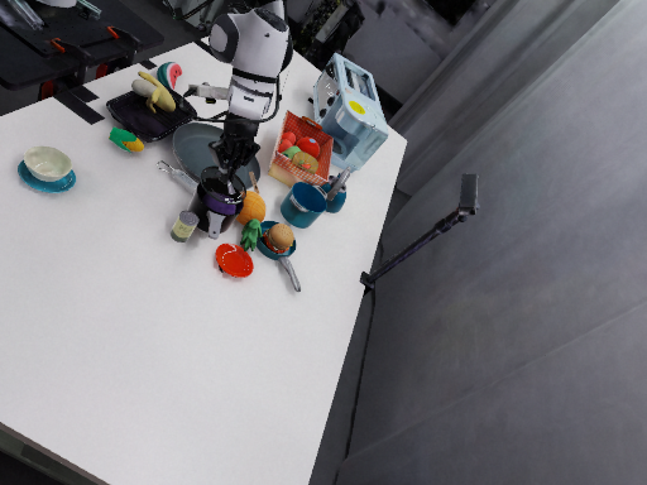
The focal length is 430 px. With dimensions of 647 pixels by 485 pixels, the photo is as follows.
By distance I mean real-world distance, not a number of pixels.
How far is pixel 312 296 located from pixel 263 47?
58.5 centimetres

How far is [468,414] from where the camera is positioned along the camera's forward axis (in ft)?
4.020

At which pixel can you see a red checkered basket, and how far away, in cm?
[290, 171], 126.9 cm

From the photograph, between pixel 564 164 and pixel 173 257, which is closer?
pixel 173 257

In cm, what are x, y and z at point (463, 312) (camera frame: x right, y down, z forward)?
(51.7, 26.0, 159.6)

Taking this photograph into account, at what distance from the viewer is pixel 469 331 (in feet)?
4.914

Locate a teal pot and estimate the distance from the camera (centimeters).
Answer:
(311, 197), 126.9 centimeters

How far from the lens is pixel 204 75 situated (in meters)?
1.442

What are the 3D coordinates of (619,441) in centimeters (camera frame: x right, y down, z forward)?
(58.3, 39.2, 84.8)

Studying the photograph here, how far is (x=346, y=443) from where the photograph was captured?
179.2cm

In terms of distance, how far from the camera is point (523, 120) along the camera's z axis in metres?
2.065

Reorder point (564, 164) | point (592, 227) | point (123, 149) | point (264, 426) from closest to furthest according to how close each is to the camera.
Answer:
1. point (264, 426)
2. point (123, 149)
3. point (592, 227)
4. point (564, 164)

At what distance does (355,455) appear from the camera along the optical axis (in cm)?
163.2

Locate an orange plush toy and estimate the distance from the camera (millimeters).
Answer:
(248, 215), 1053 millimeters

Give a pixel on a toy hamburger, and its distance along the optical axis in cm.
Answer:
(281,239), 106.4 cm

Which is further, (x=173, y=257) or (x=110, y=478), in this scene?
(x=173, y=257)

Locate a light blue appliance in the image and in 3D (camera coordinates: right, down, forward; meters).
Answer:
(346, 102), at (0.078, -0.466, 1.437)

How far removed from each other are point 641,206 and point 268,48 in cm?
106.4

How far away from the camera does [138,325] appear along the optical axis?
79.3 cm

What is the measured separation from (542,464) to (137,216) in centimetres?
105.1

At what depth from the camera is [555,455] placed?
0.944m

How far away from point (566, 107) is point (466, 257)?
743 millimetres
